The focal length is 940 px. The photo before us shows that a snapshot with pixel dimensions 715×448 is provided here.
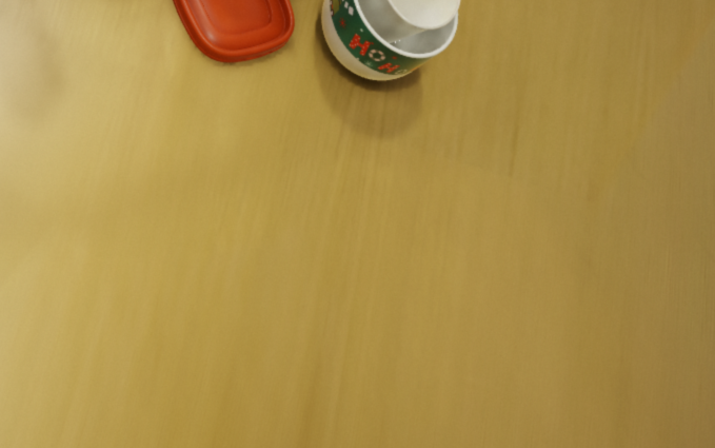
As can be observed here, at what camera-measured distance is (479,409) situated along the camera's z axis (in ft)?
3.044

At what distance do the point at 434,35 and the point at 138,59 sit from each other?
0.966 feet

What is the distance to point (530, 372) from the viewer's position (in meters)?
0.971

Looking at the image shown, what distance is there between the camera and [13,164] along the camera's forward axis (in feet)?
2.497

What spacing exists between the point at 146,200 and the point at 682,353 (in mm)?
647

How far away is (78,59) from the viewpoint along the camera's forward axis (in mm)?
812

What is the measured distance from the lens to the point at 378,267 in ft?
2.988

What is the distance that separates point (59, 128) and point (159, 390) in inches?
9.21

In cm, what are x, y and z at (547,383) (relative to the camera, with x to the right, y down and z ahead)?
(19.8, 16.6, 97.9)

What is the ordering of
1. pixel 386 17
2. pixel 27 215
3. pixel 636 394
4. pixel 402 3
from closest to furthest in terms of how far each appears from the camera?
1. pixel 27 215
2. pixel 386 17
3. pixel 402 3
4. pixel 636 394

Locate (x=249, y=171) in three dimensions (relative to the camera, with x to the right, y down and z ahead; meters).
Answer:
(-0.100, -0.048, 0.867)

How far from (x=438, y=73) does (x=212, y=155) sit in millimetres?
287

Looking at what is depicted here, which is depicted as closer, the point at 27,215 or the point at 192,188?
the point at 27,215

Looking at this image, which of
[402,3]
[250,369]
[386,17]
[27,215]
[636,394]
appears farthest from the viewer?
[636,394]

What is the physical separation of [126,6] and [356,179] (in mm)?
266

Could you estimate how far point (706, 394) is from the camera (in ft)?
3.582

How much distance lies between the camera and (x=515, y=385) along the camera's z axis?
37.69 inches

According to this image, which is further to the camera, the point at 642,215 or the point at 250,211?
the point at 642,215

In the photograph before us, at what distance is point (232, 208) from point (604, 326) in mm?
449

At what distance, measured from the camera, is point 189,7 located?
86.2 cm

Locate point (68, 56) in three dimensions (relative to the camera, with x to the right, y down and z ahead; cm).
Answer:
(-24.7, -14.3, 80.8)

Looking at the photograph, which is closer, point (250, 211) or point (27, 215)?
point (27, 215)

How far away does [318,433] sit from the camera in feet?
2.739
